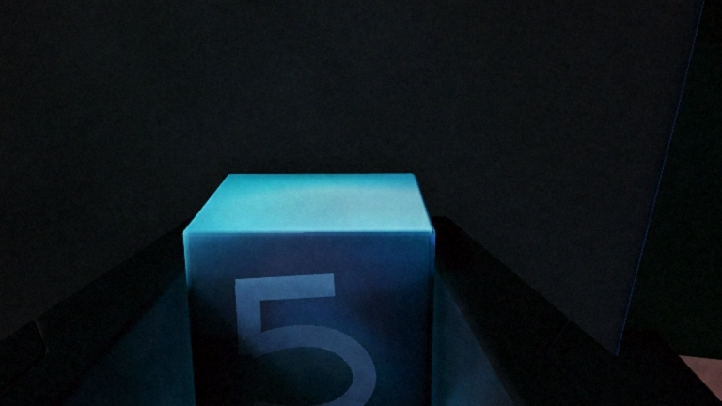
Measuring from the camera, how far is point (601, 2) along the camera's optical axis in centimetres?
13.8

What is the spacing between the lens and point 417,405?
88 millimetres

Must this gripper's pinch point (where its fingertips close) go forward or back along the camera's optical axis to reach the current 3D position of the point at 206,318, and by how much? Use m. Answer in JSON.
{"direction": "back", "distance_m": 0.022}

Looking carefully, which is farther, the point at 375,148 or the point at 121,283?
the point at 375,148

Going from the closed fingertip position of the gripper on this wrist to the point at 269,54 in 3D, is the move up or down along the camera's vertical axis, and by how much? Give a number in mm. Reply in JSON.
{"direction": "up", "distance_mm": 37}

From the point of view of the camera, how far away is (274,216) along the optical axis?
0.09 metres

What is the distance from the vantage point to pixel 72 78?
14.0cm

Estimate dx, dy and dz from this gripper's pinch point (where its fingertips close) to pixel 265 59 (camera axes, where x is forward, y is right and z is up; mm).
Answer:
(32, -11, 35)

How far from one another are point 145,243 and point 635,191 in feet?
0.34

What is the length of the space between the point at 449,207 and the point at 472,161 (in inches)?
0.43

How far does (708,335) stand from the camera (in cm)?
73.1

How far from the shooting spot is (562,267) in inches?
6.00

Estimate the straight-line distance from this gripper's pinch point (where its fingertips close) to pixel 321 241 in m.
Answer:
0.03

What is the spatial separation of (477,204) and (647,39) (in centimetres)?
4.7

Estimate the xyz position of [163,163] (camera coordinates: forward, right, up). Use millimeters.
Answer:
(145, -41, 8)

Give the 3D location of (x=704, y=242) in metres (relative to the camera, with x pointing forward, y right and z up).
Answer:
(0.703, 0.345, -0.040)

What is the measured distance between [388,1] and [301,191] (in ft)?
0.18

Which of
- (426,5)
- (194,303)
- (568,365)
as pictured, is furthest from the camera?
(426,5)

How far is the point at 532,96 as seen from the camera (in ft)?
0.47

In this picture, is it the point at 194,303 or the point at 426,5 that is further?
the point at 426,5

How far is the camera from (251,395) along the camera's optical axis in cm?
8.8

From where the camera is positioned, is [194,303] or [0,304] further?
[0,304]

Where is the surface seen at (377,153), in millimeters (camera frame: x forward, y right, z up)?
(145, 3, 10)

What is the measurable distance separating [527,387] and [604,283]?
10.1 cm

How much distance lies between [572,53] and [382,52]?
0.125 feet

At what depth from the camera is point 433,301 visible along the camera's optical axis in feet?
0.29

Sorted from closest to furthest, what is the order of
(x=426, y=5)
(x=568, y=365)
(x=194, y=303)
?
(x=568, y=365), (x=194, y=303), (x=426, y=5)
